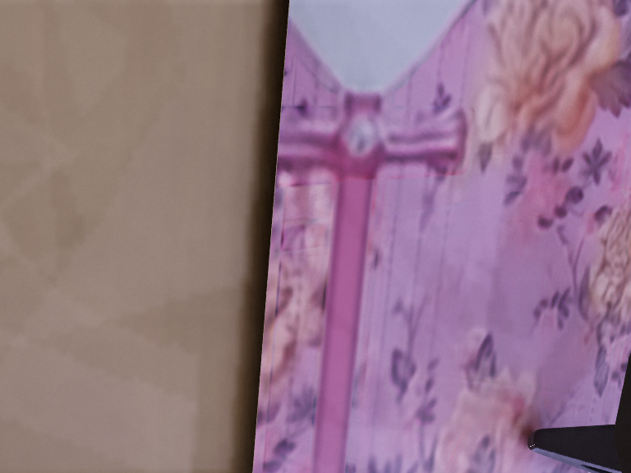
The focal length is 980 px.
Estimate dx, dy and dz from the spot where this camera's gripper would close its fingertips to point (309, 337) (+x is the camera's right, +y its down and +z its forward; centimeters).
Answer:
(0.1, 0.3, 10.2)

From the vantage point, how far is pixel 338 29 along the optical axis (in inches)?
8.05

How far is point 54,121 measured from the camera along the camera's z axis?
17.8 centimetres

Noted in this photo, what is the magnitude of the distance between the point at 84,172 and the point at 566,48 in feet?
0.448

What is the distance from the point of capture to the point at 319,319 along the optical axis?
220 mm

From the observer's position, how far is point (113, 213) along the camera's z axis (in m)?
0.189

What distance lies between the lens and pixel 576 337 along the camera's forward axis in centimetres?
28.9

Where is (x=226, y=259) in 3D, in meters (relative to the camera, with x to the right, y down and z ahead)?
(-0.019, 0.005, 0.208)

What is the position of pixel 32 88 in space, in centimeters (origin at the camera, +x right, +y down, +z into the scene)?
(-5.1, -2.7, 17.4)

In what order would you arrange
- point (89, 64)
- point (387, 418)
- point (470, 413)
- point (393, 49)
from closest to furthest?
point (89, 64)
point (393, 49)
point (387, 418)
point (470, 413)

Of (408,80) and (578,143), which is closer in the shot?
(408,80)

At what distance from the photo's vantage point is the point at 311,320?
0.717ft

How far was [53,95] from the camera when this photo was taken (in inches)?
6.95

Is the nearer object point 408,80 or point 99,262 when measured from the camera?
point 99,262

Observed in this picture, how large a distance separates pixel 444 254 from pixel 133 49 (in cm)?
9.8

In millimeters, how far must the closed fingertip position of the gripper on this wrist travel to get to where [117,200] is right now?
85

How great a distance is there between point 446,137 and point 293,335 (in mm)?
61

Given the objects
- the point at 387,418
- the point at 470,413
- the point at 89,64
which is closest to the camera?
the point at 89,64

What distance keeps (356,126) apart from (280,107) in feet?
0.059

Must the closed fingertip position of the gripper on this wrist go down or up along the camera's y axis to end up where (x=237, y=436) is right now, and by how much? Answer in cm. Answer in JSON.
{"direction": "down", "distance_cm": 2.6}

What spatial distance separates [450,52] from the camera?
22.9 centimetres

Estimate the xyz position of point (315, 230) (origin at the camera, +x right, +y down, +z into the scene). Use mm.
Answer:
(0, -1, 213)

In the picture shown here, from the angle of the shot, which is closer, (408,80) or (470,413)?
(408,80)

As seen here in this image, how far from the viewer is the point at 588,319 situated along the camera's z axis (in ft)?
0.954

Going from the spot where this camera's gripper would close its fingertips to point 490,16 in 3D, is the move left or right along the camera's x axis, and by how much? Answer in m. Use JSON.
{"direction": "right", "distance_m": 0.045}

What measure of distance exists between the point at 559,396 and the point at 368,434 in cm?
7.7

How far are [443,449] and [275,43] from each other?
0.122 m
